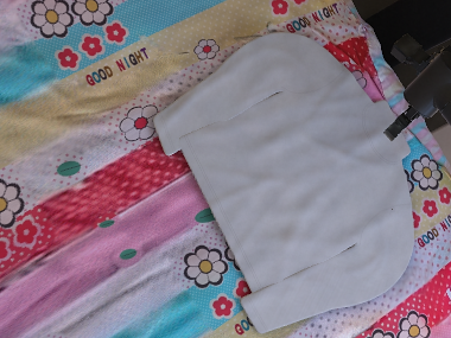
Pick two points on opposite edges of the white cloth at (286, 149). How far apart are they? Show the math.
Real size ≈ 61.8 cm
Edges: (236, 50), (364, 302)
Size in the image = sqrt((364 - 236)^2 + (302 - 50)^2) = 283 px
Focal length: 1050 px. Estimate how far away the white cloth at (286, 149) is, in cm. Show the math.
Depth = focal length * real size / size in the image = 1050 * 61.8 / 283 = 229.3 cm
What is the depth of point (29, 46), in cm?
208.3
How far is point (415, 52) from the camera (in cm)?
215.5
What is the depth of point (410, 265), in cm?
240.9
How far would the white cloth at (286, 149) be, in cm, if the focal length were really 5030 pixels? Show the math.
Depth = focal length * real size / size in the image = 5030 * 61.8 / 283 = 1098.4 cm
